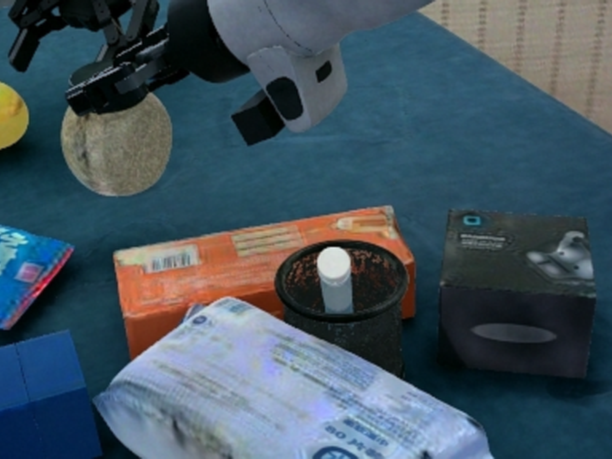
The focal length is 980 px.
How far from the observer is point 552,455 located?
64.3 centimetres

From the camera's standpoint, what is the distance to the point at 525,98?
3.521ft

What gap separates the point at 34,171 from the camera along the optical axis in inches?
39.11

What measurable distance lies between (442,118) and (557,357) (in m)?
0.408

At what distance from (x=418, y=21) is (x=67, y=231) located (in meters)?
0.589

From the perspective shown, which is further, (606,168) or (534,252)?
(606,168)

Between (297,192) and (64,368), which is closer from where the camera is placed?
(64,368)

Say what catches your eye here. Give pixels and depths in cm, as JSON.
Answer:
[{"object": "clear tube", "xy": [333, 297], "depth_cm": 59.7}, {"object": "speckled jar", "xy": [113, 147], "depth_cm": 76.3}, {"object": "black box", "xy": [528, 262], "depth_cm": 69.7}, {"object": "blue block", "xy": [59, 408], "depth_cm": 62.8}]

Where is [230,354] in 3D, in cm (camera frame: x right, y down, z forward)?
(-4.8, 7.9, 61.7)

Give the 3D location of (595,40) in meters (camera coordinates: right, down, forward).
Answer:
(0.401, -0.262, 1.357)

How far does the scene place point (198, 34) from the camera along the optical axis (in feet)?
2.183

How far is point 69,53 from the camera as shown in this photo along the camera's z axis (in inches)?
48.92

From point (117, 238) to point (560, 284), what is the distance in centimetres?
40.5

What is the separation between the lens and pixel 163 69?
2.278 ft

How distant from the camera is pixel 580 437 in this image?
0.654 meters

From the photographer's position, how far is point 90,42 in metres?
1.270

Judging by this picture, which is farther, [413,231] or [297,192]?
[297,192]

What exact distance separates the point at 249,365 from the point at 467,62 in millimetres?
657
